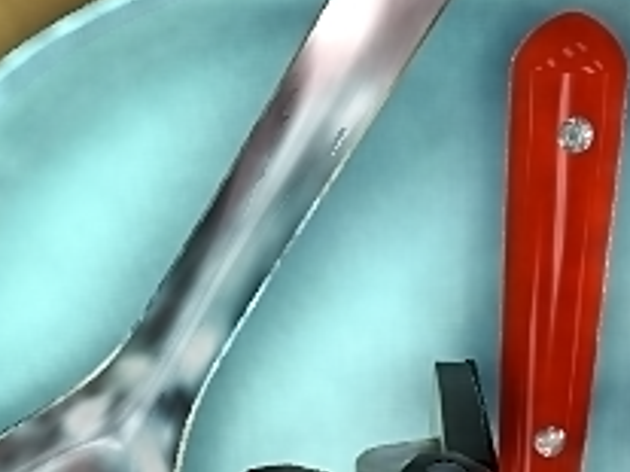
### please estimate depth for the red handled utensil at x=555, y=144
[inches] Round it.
Roughly 6 in

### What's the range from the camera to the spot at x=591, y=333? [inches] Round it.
Roughly 6 in

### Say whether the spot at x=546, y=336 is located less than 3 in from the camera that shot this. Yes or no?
No

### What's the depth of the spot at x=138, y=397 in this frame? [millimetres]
Roughly 173 mm

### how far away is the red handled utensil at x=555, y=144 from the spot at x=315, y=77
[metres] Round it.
Roughly 0.04 m

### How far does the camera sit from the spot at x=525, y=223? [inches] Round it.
Roughly 6 in

